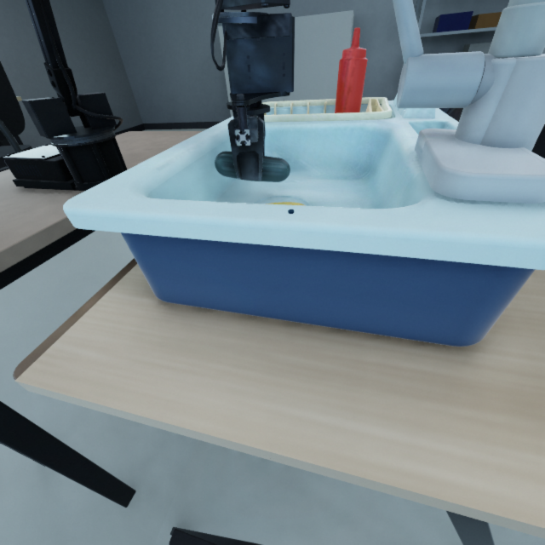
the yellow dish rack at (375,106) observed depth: 33.1 cm.
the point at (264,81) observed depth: 19.8 cm.
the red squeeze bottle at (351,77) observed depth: 32.5 cm.
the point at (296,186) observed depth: 29.5 cm.
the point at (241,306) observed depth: 18.0 cm.
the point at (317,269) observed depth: 14.2 cm.
